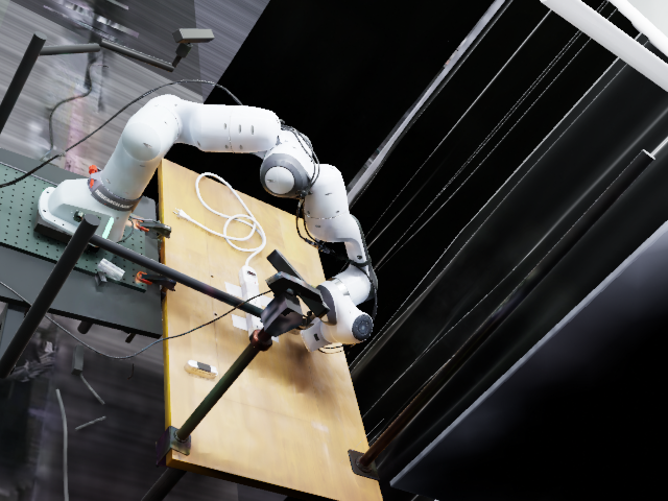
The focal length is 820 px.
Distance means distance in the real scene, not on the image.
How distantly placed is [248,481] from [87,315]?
54.5 cm

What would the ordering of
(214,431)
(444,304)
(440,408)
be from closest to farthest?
(214,431)
(440,408)
(444,304)

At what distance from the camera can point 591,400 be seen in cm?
156.3

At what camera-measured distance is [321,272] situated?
2.746 m

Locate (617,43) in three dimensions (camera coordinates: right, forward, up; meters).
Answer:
(0.424, 1.232, 0.310)

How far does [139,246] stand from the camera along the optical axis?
7.294 feet

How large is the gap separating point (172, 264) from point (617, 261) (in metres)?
1.175

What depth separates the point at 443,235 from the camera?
7.860 feet

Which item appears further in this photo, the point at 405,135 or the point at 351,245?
the point at 405,135

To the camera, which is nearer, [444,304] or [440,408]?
[440,408]

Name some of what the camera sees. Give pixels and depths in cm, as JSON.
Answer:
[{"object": "small silver bar", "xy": [210, 372], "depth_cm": 201.4}, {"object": "white power cord", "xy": [188, 218], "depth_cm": 247.6}]

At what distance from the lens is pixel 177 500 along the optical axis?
267.5cm

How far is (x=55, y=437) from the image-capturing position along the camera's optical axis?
2567mm

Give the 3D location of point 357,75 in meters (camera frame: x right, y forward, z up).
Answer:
(0.076, 2.670, 0.570)

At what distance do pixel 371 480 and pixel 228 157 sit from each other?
120.3 cm

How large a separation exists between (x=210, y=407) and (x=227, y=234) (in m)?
0.897

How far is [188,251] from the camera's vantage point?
7.795 feet

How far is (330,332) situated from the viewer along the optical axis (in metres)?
2.152
